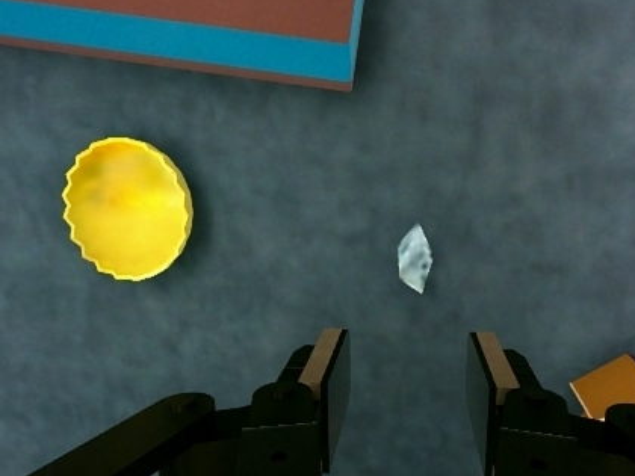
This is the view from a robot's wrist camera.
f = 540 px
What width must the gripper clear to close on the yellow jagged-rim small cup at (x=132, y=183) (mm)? 46 millimetres.
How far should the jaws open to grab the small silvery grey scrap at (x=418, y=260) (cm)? 1.3 centimetres.
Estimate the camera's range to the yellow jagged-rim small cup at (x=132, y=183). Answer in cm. 21.0 centimetres.
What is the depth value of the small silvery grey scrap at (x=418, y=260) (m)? 0.210 metres.
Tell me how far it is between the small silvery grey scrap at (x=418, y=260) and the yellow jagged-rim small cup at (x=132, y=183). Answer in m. 0.114 metres.
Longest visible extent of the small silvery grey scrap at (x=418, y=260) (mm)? 26 millimetres.
